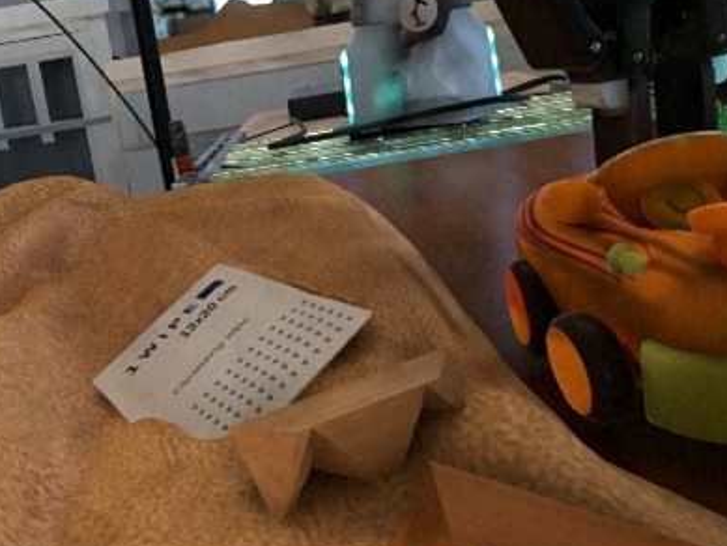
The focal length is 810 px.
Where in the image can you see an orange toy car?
(673,227)

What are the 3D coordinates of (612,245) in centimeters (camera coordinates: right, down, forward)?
(6.5, -0.8, 23.3)

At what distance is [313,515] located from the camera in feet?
0.630

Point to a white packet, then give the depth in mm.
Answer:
(230, 330), 258 mm

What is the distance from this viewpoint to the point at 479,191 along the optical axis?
0.524 meters

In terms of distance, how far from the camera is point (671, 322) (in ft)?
0.666

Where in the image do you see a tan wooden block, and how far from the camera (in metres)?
(361, 436), 0.193 metres

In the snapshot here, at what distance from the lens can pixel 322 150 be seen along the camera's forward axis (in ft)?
2.785

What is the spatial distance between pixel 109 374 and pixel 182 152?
592mm

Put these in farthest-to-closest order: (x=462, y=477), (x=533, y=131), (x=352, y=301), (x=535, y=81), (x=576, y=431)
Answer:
(x=535, y=81), (x=533, y=131), (x=352, y=301), (x=576, y=431), (x=462, y=477)

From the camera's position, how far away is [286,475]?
18.8cm

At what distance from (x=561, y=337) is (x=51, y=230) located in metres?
0.267

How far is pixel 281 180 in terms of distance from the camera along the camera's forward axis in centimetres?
58.0

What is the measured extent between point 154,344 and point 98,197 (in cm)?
18.4

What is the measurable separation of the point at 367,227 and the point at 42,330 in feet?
0.652

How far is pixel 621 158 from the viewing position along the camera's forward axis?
0.800ft

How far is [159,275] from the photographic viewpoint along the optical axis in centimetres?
31.9

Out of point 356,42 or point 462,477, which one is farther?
point 356,42

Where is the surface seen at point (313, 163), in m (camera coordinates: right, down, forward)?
(-0.050, -0.105, 0.779)

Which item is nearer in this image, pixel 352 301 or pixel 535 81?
pixel 352 301
